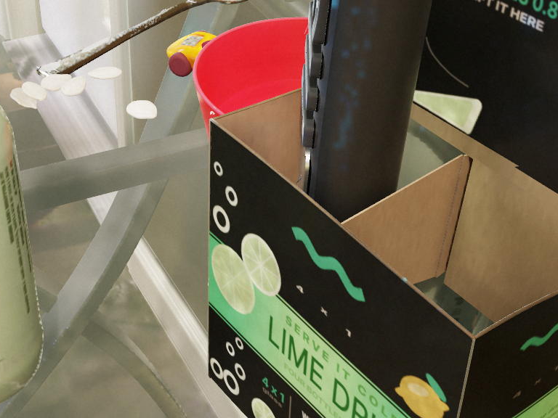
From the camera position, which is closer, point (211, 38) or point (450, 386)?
point (450, 386)

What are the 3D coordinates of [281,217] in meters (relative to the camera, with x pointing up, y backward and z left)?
(-0.002, -0.246, -0.001)

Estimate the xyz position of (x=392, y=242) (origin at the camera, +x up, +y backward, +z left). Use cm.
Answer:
(-1.0, -25.3, -3.3)

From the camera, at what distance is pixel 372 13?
20.6 centimetres

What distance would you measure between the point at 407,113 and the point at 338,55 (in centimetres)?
3.0

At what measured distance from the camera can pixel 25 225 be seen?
286 mm

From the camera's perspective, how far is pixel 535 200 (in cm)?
24.2

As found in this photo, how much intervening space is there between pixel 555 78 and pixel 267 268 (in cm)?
9.8

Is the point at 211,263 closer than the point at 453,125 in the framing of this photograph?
No

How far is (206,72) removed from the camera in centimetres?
42.5

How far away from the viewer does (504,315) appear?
0.27m

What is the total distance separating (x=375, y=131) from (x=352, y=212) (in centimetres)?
2.7

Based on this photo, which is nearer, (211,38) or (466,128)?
(466,128)

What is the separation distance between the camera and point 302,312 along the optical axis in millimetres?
254

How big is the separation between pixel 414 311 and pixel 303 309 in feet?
0.17

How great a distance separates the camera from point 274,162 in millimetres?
285

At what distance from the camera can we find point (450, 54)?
0.25 metres
